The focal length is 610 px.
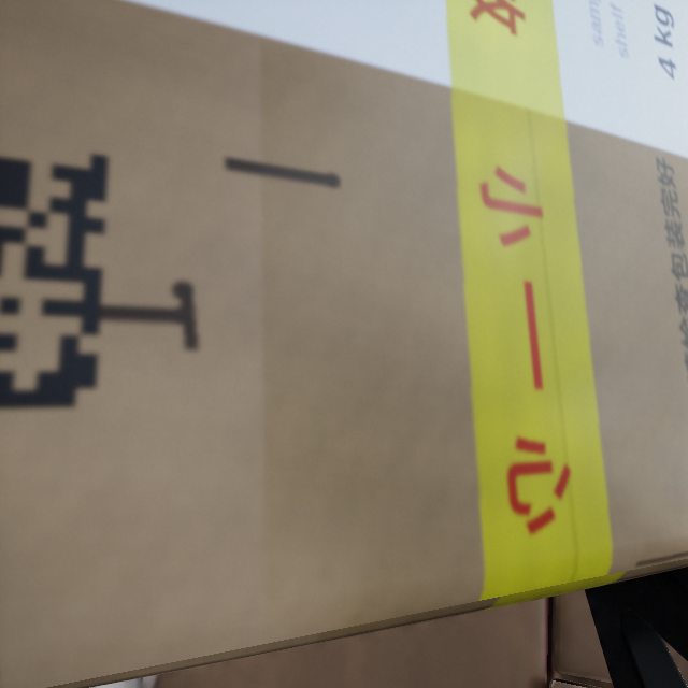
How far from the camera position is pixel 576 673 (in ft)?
0.817

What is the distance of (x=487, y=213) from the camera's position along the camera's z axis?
6.5 centimetres

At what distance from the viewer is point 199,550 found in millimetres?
45

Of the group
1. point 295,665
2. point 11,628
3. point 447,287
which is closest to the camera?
point 11,628

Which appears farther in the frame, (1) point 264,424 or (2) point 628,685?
(2) point 628,685

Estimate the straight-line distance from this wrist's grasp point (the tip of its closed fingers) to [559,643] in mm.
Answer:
193

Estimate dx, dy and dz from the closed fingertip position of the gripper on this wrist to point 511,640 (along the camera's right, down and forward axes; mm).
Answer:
(73, 89, 154)

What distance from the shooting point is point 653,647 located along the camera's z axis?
9.5cm

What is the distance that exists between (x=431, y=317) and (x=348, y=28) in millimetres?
30

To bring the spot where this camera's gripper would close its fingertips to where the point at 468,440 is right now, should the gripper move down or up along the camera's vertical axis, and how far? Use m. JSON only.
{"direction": "up", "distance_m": 0.030}

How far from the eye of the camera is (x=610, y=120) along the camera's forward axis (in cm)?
7.8

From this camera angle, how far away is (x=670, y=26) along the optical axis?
9.0 cm

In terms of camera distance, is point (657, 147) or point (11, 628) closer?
point (11, 628)

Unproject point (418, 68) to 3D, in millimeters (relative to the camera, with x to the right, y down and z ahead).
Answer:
(8, -29, 64)

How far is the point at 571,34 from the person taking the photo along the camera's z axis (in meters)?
0.078

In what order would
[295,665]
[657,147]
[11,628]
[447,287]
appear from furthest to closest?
[295,665]
[657,147]
[447,287]
[11,628]

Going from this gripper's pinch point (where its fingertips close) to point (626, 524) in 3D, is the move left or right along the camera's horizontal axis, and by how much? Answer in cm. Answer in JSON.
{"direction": "right", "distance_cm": 3.1}

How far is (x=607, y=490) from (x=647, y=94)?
0.054m

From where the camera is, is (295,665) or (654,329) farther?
(295,665)

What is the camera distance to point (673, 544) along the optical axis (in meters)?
0.069

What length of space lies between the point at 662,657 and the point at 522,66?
0.291 ft

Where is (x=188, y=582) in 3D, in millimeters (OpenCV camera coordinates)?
(-11, 17, 44)

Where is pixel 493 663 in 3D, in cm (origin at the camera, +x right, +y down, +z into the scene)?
(6.5, 13.8, 26.4)

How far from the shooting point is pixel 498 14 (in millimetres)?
72

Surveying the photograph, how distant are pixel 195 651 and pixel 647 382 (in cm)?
5.7

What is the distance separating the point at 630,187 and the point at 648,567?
0.046m
